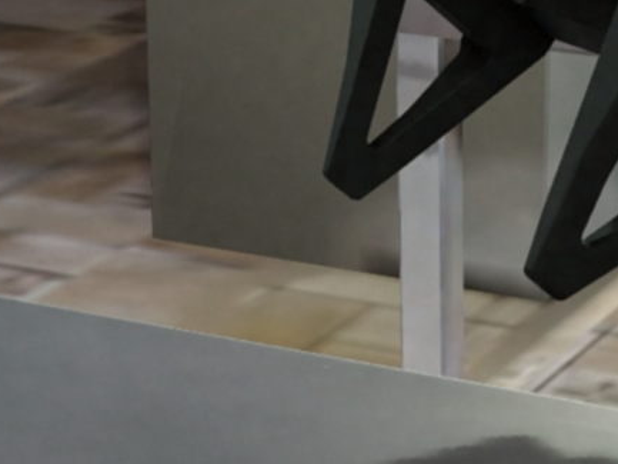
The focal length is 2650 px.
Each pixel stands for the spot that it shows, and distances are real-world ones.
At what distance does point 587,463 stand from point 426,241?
966mm

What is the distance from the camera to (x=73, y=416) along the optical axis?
2.790 ft

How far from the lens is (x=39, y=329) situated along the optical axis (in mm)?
927

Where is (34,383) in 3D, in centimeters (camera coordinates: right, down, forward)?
(-9.1, 5.0, 87.8)

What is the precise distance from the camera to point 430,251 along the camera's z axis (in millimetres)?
1777

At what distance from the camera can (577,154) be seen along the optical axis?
26.02 inches

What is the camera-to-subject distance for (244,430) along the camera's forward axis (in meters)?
0.84

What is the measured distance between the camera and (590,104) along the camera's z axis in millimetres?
660

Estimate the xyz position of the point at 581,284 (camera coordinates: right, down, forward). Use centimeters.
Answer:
(6.9, 1.3, 67.5)

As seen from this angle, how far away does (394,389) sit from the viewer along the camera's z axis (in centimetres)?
87.1

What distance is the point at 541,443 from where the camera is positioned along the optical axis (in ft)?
2.72

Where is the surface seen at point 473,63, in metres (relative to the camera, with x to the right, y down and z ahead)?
(0.047, -0.049, 0.776)

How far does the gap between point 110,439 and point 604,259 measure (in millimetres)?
217

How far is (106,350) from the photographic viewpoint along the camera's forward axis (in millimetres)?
907
